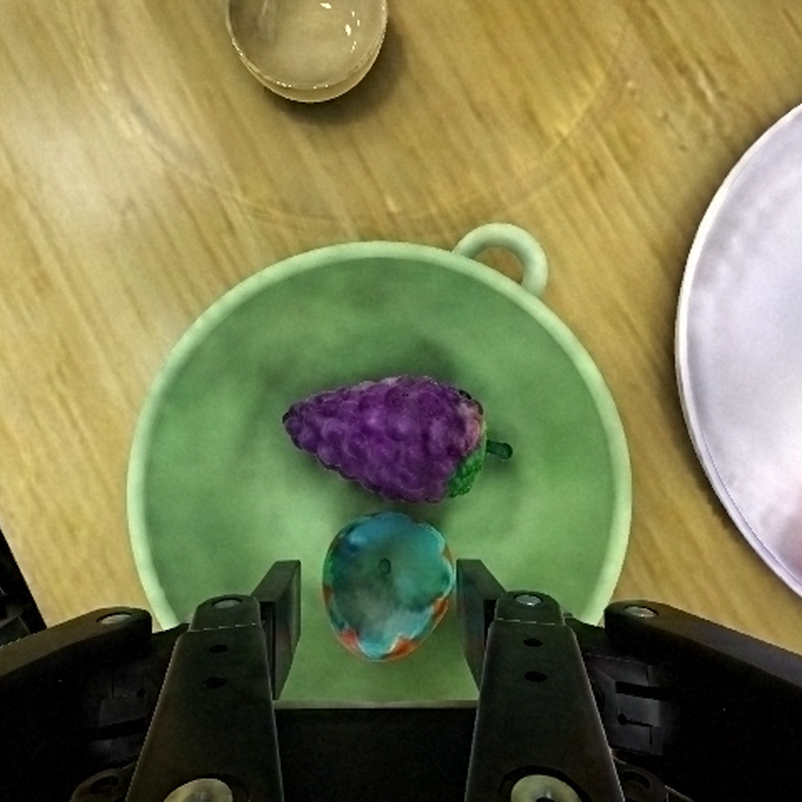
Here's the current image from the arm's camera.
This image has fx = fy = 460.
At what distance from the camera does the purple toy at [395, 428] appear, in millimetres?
151 mm
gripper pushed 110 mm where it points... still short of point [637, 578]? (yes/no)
no
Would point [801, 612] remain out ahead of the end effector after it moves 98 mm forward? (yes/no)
no
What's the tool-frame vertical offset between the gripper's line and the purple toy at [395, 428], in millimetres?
up 47 mm
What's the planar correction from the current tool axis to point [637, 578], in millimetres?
right 108 mm / down 15 mm
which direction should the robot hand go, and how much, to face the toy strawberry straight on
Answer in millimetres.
left 3 mm / up 0 mm
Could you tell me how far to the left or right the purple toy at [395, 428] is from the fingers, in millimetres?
right 5 mm
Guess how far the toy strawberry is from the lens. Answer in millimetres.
140 mm
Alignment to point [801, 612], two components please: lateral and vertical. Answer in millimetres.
right 176 mm / down 29 mm
